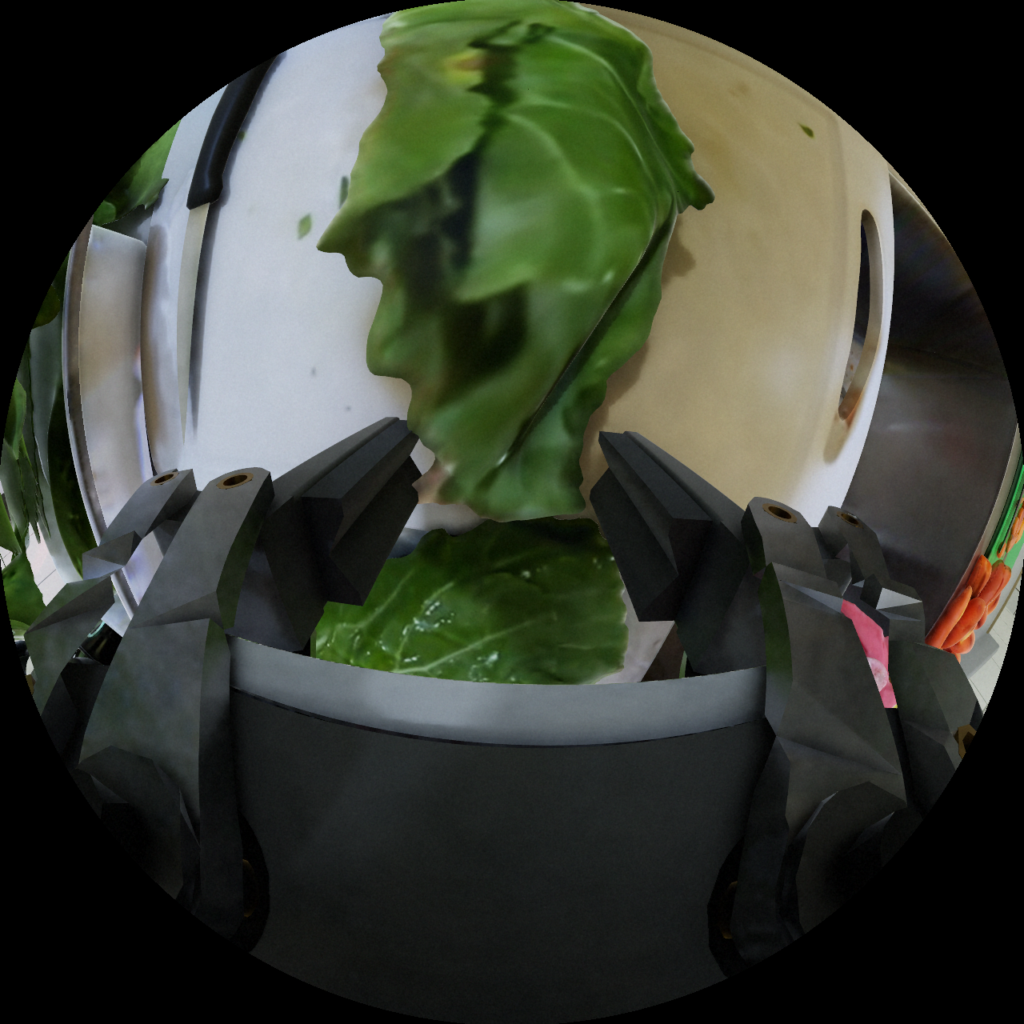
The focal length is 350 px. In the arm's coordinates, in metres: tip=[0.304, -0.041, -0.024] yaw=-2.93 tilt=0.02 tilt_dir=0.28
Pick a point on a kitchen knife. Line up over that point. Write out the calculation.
Kitchen knife: pixel (183, 361)
Where the gripper would land: (513, 431)
Error right in the picture: about -0.165 m
Error up in the picture: about 0.041 m
Picture right, in the arm's axes = (cos(yaw), sin(yaw)) = (cos(-2.93), sin(-2.93)) = (-0.978, -0.210)
Picture up, in the arm's axes = (-sin(yaw), cos(yaw)) = (0.210, -0.978)
Move = error right * picture right + error up * picture up = -0.165 * (-0.978, -0.210) + 0.041 * (0.210, -0.978) = (0.170, -0.005) m
Goal = tip + move = (0.304, -0.041) + (0.170, -0.005) = (0.474, -0.046) m
Distance to move = sqrt(0.170^2 + (-0.005)^2) = 0.170 m
Lined up before the move (within 0.02 m)? 0.170 >= 0.02, so no
